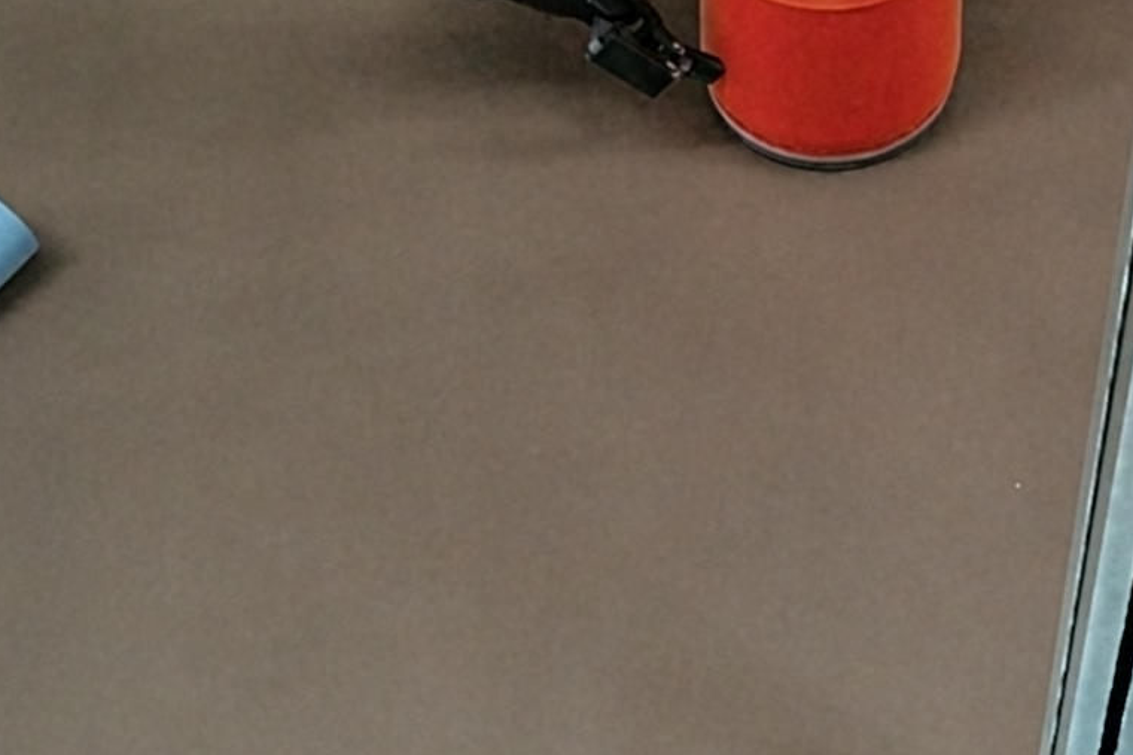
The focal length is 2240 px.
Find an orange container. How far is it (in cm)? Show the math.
Location: (825, 82)
Endpoints: (719, 56), (960, 48)
Size in pixels = √((960 - 719)² + (56 - 48)²) = 241 px
True size ≈ 16.8 cm
Distance from the camera = focal length × true size / size in pixels = 2240 × 16.8 / 241 = 156.1 cm
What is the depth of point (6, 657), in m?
1.35
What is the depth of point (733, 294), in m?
1.52
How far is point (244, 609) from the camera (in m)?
1.37
